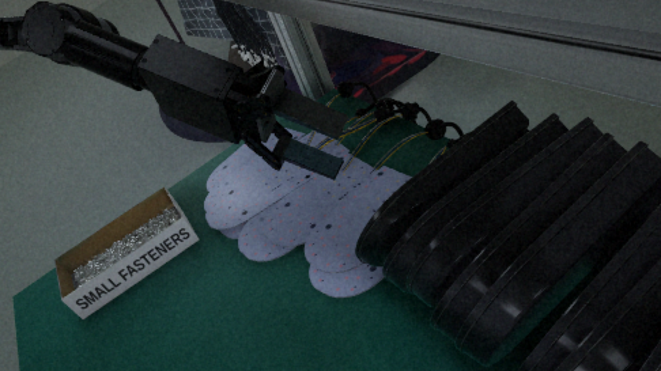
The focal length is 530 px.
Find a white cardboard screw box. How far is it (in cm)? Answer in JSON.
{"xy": [123, 280], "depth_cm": 67.2}
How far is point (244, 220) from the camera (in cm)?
66.9
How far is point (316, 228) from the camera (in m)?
0.605
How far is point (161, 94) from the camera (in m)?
0.535
